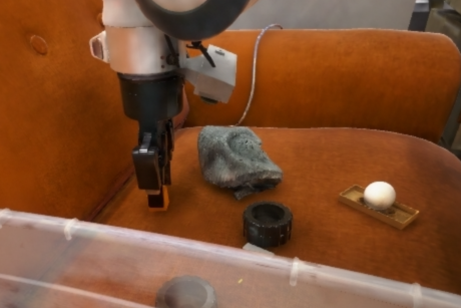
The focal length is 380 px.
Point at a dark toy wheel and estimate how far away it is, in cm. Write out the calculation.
Location: (273, 226)
Edges: (242, 224), (292, 224)
Span in the image = 292 - 242 = 50 px
Physical span ≈ 5.8 cm
Distance from the camera = focal length * physical span / span in the image = 380 * 5.8 / 50 = 44.1 cm
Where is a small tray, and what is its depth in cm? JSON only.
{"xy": [399, 221], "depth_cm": 47.0}
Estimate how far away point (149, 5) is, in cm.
27.8
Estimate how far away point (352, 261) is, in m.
0.42
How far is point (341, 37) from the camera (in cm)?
75.5
